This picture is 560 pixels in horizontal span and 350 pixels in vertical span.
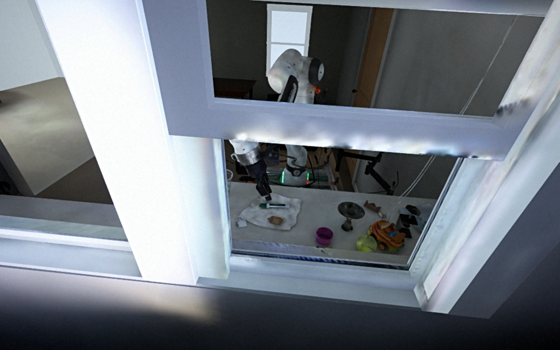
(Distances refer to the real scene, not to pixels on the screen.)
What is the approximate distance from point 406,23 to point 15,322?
2.750 metres

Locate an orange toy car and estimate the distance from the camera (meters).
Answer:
[385,229], 0.867 meters

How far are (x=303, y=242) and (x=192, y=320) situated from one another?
413 millimetres

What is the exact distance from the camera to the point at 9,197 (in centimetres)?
132.2

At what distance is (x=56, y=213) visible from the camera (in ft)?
4.050

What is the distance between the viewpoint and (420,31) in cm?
169.9

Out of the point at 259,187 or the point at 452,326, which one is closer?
the point at 452,326

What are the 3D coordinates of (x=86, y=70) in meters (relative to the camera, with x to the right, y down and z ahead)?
(-0.289, -0.156, 0.371)

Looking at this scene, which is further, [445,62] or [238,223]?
[445,62]

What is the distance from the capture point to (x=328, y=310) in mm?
648

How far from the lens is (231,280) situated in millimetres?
649

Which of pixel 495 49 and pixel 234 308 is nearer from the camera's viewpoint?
pixel 234 308

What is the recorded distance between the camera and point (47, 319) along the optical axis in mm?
808

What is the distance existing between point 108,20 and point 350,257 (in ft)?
2.446

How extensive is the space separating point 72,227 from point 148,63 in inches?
27.70

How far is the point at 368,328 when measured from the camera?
0.680m

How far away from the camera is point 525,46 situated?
2.924ft

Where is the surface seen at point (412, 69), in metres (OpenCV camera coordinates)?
(0.943, -0.756, 1.776)
